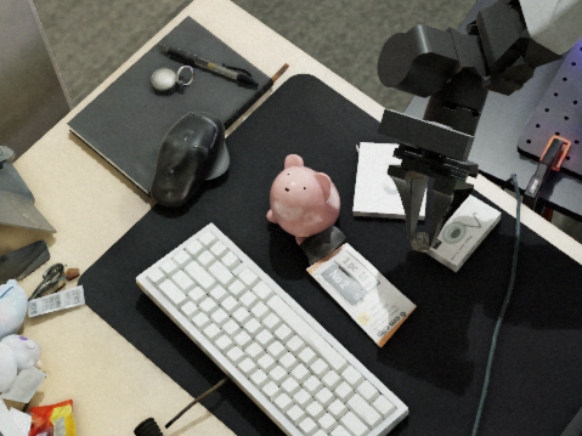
Q1. The white keyboard at (x=283, y=362) — depth in meters?
A1. ~1.5 metres

Q2. Tell me the distance between the pink piggy bank at (x=308, y=208) and the black notebook at (x=126, y=128). Measure in meters.
A2. ~0.3 metres

Q3. how far away is the spot at (x=215, y=379) from the camera in this shot
Measure in meters.
A3. ~1.6 metres

Q4. what is distance between the spot at (x=395, y=358) and the spot at (x=489, y=219)
Measure in meters.
A4. ~0.2 metres

Q5. what is distance of the flat clip packaging at (x=365, y=295) to the camera
Measure in meters.
A5. ~1.6 metres

Q6. What's the distance between the flat clip packaging at (x=365, y=295) and the spot at (x=374, y=33) in meters?
A6. ~1.2 metres

